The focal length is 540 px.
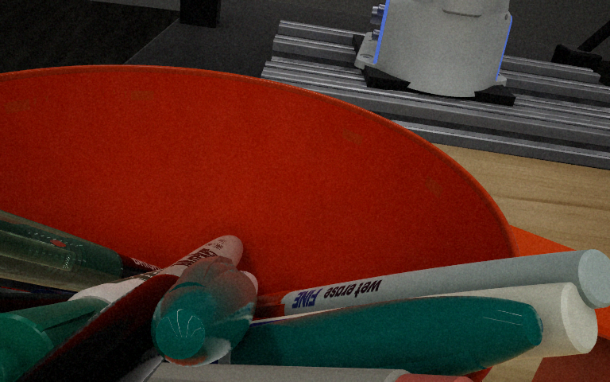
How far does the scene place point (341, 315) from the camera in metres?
0.07

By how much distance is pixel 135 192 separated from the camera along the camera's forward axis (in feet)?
0.58

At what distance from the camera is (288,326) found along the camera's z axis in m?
0.08

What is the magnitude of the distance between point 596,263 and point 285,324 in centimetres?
4.4

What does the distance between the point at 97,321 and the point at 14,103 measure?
0.322ft

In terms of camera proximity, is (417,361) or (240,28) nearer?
(417,361)

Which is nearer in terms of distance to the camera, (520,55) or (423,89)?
(423,89)

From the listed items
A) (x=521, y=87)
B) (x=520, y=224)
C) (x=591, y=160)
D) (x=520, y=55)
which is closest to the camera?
(x=520, y=224)

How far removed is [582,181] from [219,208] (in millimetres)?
260

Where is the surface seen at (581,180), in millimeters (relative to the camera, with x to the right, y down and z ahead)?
(176, -7, 343)

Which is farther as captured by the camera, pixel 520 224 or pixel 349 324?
pixel 520 224

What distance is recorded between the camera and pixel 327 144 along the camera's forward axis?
6.58 inches

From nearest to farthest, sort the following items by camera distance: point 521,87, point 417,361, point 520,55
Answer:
1. point 417,361
2. point 521,87
3. point 520,55

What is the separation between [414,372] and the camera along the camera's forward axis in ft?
0.21

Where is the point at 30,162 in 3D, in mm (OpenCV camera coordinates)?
(-78, -8, 153)

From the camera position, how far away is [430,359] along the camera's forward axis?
2.44 inches

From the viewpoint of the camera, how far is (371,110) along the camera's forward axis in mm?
570

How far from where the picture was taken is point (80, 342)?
0.209 ft

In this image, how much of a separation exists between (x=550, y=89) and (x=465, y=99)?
203 millimetres

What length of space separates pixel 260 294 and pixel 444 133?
44.0cm

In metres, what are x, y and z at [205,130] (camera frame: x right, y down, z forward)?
(-0.033, -0.020, 0.175)

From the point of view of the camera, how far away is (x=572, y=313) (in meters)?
0.06

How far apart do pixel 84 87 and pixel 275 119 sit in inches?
2.26
